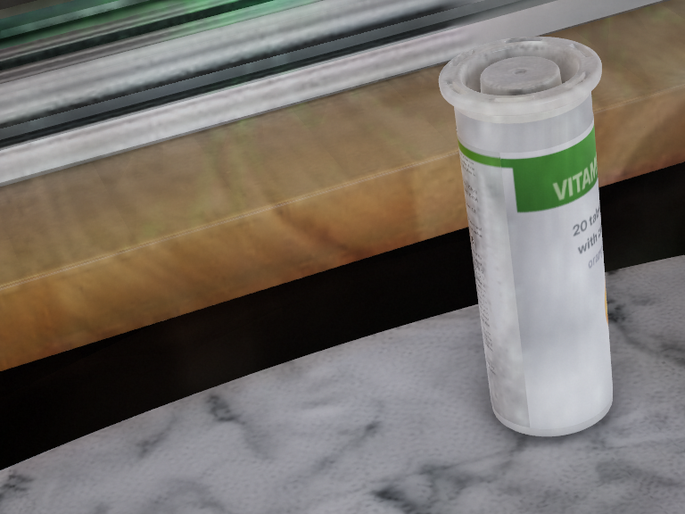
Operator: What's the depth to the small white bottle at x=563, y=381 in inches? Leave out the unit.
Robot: 15.3
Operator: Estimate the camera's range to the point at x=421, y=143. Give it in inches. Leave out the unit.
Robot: 23.5
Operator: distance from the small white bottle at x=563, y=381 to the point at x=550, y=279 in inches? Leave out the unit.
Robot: 1.1
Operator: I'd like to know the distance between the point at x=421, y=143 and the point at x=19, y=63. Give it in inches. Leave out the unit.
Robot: 5.8
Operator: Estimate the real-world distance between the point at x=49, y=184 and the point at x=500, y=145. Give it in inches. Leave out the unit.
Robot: 11.2
